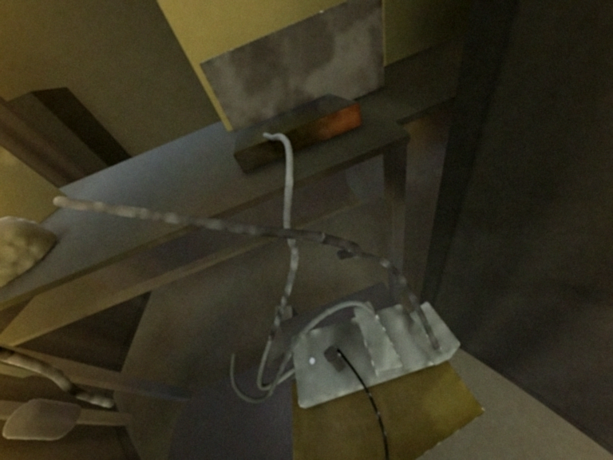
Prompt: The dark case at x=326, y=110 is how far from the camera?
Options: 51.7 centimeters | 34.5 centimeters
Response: 34.5 centimeters

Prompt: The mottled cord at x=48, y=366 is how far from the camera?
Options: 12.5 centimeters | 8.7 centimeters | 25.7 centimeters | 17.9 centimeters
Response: 12.5 centimeters

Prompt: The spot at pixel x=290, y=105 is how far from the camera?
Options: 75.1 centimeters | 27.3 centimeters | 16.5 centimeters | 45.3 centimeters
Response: 45.3 centimeters

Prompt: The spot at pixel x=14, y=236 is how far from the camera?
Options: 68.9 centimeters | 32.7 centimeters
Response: 32.7 centimeters

